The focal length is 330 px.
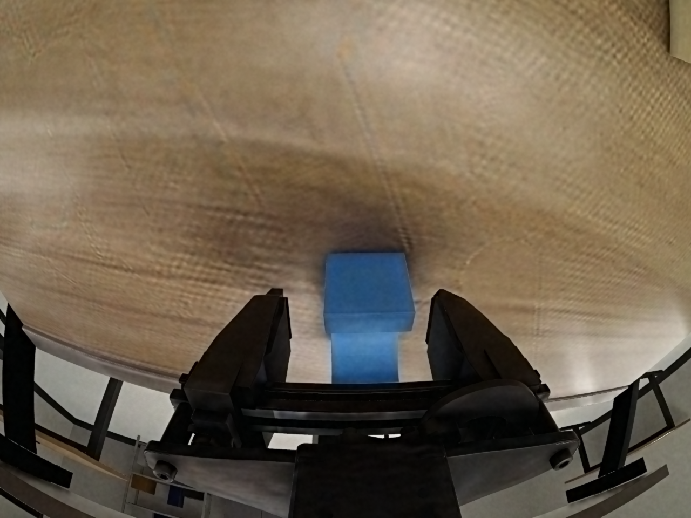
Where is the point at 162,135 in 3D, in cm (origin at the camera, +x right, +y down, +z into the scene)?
(-5.9, -4.0, 8.9)

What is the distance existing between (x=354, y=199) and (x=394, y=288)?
0.108ft

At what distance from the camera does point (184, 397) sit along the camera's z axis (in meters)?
0.071

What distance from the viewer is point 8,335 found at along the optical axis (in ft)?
0.535

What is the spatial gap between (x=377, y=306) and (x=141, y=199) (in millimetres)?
95

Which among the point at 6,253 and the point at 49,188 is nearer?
the point at 49,188

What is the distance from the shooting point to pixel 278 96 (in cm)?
8.3

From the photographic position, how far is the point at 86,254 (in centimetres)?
12.3

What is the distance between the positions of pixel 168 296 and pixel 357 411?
0.378ft

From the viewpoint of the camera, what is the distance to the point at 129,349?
0.181 m

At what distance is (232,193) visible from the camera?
10.5 cm

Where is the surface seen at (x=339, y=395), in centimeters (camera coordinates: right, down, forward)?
(-0.2, 3.5, 7.8)

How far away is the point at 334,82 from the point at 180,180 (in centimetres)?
6.1

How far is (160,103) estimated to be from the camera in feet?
0.267

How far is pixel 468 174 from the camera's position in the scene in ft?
0.330

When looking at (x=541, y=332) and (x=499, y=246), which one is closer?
(x=499, y=246)

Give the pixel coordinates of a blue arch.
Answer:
[373, 279]
